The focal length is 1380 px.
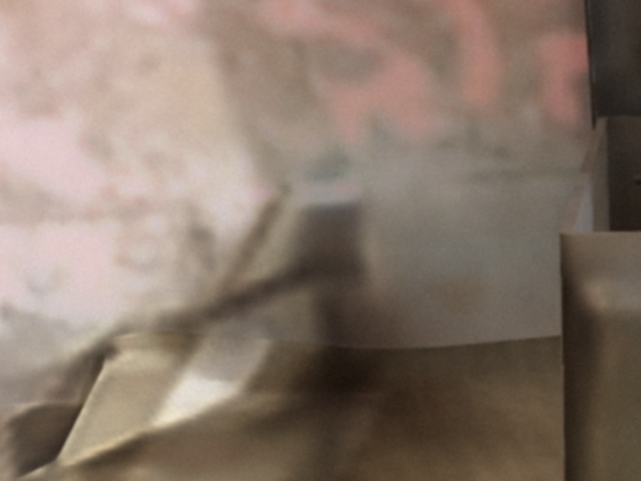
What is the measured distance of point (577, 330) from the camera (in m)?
0.218

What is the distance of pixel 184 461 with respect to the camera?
0.992 feet

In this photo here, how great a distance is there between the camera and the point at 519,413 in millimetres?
324

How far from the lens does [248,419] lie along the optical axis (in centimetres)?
32.8

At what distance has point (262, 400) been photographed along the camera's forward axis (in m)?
0.341

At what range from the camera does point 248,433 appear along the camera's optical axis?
32.0cm

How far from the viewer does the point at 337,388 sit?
34.6 centimetres

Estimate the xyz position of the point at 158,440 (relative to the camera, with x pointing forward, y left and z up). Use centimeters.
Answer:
(30.8, 3.6, -4.5)

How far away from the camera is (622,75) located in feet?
1.128

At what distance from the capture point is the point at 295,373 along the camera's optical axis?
35.0 centimetres
